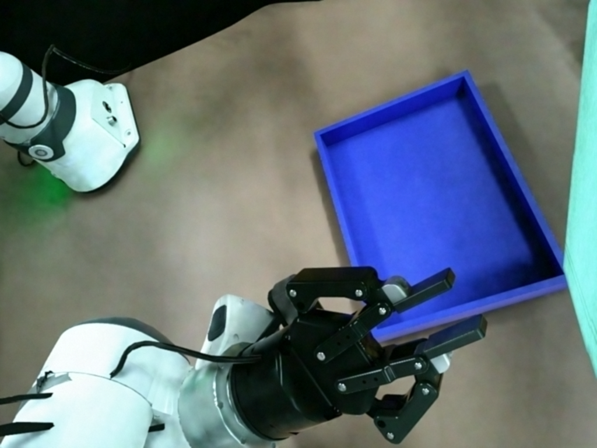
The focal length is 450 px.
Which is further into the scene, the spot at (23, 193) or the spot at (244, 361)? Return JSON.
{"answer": "spot at (23, 193)"}
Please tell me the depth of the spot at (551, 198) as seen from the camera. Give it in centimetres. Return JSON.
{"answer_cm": 55.2}
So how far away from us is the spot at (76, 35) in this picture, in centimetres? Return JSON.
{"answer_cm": 82.0}
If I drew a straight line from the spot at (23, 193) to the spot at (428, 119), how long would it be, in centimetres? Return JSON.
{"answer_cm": 77.2}
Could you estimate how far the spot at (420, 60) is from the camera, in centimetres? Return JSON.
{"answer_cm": 68.6}
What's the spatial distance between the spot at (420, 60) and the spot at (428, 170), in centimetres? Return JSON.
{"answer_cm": 18.8}
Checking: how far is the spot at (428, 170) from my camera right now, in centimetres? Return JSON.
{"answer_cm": 61.4}
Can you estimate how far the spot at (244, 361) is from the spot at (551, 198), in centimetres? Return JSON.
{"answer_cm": 43.0}
